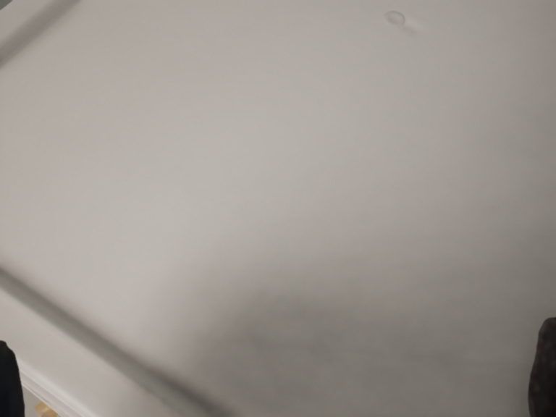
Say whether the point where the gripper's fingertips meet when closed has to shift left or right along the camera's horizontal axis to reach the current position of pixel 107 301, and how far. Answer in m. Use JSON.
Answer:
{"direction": "left", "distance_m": 0.046}

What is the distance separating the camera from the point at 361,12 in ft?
0.744

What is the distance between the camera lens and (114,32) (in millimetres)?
219

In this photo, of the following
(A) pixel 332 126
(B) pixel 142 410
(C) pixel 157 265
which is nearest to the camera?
(B) pixel 142 410

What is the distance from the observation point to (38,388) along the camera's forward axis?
24.3 cm

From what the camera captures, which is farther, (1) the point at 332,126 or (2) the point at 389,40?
(2) the point at 389,40

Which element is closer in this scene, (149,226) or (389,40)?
(149,226)

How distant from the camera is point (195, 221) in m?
0.180

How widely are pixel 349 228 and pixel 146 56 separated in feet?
0.310

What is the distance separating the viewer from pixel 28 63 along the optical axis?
21.1 cm

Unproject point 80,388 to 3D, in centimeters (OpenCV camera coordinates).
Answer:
(-4.8, 4.4, 15.0)

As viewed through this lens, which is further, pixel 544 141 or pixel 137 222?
pixel 544 141

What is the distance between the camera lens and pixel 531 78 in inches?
8.47

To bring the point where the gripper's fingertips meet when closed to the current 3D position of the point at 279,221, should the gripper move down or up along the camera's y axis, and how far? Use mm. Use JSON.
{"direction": "up", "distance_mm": 25}

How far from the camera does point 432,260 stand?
0.584ft

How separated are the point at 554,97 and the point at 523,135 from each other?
22 millimetres

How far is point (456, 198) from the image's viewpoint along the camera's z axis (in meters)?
0.189

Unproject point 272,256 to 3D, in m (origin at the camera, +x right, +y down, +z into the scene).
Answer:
(-0.002, 0.014, 0.176)

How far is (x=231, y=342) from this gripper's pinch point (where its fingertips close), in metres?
0.039

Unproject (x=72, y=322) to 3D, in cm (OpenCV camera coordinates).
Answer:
(-5.4, 3.0, 16.2)

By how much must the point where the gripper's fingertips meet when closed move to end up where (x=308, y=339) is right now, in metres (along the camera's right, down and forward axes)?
(0.008, 0.006, 0.038)

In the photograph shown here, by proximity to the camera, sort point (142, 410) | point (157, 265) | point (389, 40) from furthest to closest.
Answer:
1. point (389, 40)
2. point (157, 265)
3. point (142, 410)

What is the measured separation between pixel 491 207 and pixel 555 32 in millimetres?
84

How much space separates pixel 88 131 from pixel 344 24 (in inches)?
3.88

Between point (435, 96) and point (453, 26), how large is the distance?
3.5 cm

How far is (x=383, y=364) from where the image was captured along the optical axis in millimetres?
162

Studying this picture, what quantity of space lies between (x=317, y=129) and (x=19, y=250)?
9.7 cm
